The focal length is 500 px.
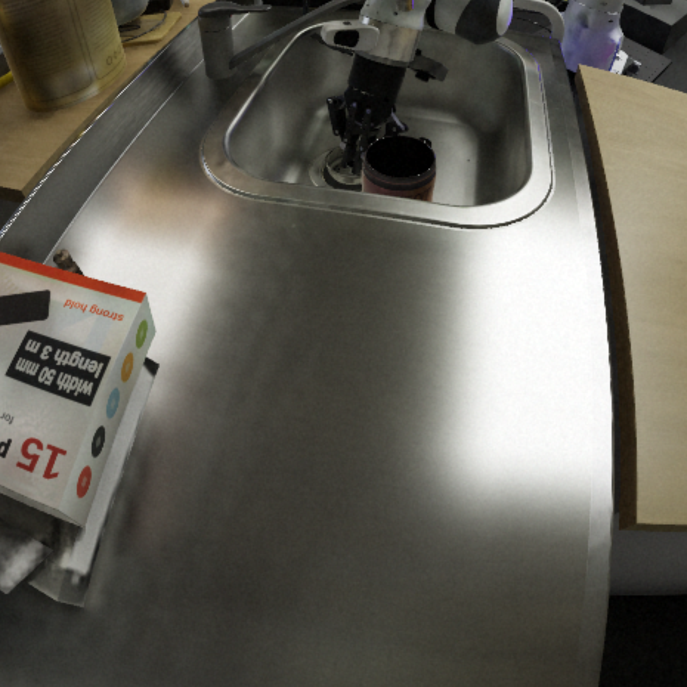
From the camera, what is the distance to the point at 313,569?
30.7 centimetres

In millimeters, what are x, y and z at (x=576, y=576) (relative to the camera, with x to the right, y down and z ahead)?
(153, 164, 292)

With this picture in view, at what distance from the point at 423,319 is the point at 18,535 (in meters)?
0.346

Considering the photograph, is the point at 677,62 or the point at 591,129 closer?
the point at 591,129

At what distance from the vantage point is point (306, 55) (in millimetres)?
698

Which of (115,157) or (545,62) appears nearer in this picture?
(115,157)

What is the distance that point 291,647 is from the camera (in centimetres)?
28.0

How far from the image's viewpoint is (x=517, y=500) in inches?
12.74

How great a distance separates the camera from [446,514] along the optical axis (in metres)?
0.322

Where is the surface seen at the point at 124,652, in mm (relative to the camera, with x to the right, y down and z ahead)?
(-146, 211, 274)

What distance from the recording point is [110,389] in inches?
11.88

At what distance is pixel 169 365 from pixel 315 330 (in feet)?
0.396

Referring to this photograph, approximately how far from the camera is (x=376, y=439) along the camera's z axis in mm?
351

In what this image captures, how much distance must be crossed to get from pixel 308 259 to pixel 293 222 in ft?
0.158

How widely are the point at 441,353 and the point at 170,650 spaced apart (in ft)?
0.959

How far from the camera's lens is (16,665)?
26.0 cm

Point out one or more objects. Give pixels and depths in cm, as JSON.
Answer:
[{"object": "faucet spout", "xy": [405, 2], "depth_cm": 46.0}]

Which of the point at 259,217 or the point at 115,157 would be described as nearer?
the point at 259,217
